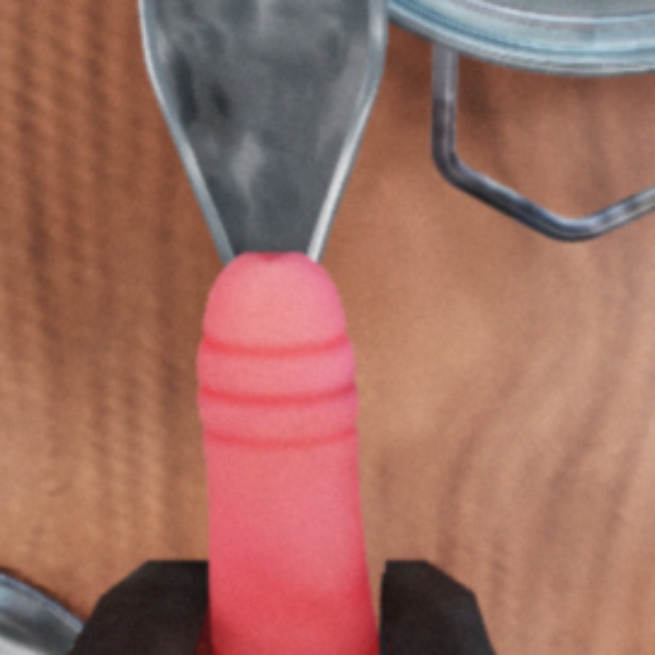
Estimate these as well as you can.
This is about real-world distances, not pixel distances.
I want to know how far pixel (289,59) is from pixel (515,644). Tell me briefly.
Just about 138 mm.

How far back from the lens is pixel (515,644)? Tell me briefly.
Around 195 mm.

please estimate depth for pixel (134,265)
Tell me briefly.
Maybe 160 mm.

Q: distance between pixel (224,238) and pixel (81,411)? Tell me briefly.
About 79 mm apart.

Depth check: is pixel (369,8) in front of pixel (81,411) from the camera's point of view?
yes

Distance of pixel (369,8) relative to pixel (134,265)? Tell me briefly.
Looks like 76 mm.

I need the depth offset of pixel (146,294) relative to pixel (224,238), please. Tell me briefly.
Just about 58 mm.

